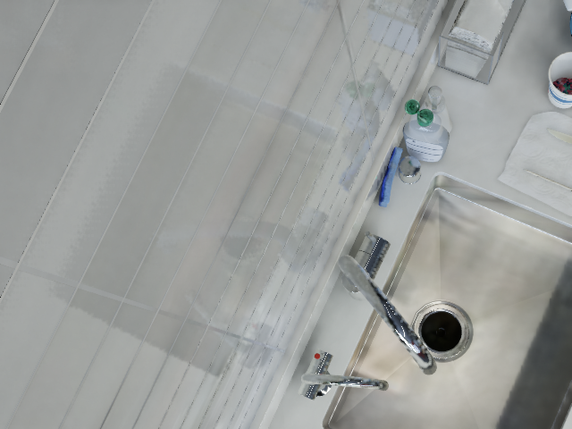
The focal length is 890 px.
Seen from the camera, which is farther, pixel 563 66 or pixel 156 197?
pixel 563 66

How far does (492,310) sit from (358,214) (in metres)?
0.410

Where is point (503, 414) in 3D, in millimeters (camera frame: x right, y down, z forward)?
(451, 414, 1845)

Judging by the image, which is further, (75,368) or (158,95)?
(75,368)

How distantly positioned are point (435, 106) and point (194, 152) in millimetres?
929

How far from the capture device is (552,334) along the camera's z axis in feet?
6.106

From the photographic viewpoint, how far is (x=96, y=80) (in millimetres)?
571

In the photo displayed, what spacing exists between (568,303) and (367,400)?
46.9 centimetres

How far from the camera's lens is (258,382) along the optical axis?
1.545 metres

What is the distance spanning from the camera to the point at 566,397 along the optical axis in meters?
1.824

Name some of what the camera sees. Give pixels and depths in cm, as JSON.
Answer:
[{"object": "white napkin", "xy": [535, 142], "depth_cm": 177.3}, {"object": "soap bottle", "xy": [433, 137], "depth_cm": 164.2}, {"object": "blue sponge", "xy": [384, 189], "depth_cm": 173.0}, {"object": "paper cup", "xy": [562, 69], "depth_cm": 174.5}]

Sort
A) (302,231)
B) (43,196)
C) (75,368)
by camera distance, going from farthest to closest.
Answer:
(302,231) > (75,368) > (43,196)

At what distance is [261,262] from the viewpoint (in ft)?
3.923

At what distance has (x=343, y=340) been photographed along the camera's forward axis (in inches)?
69.11

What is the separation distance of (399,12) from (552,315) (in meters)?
0.818

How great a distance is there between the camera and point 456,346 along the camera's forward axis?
6.213 ft

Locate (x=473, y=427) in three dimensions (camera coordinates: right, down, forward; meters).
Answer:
(0.389, 0.442, 1.849)

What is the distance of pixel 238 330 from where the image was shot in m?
1.233
